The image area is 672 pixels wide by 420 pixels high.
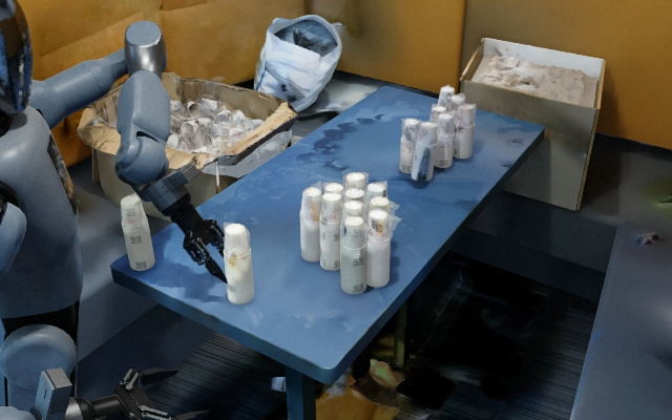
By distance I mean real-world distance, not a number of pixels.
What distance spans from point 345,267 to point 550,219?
1173 mm

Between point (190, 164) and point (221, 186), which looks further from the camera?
point (221, 186)

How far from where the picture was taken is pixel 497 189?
1961 millimetres

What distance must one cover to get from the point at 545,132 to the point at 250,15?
137.6cm

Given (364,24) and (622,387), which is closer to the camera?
(622,387)

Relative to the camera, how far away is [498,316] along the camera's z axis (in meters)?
2.813

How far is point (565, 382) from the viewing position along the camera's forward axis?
99.05 inches

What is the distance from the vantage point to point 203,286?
1.574m

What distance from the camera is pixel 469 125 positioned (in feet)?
6.579

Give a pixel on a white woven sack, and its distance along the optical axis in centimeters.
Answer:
(299, 59), 268.3 centimeters

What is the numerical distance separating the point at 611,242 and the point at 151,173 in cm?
157.5

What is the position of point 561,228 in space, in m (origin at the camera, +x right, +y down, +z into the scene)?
(0.761, 0.062, 2.437)

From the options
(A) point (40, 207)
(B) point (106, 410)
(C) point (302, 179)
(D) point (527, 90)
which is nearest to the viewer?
(B) point (106, 410)

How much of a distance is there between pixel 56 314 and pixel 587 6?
202.3cm

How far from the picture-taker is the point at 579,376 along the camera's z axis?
2.541 m

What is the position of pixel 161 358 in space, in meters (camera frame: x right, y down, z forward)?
(-0.609, 0.517, 2.512)

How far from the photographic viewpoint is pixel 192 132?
2481 mm

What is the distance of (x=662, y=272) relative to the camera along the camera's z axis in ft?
6.831
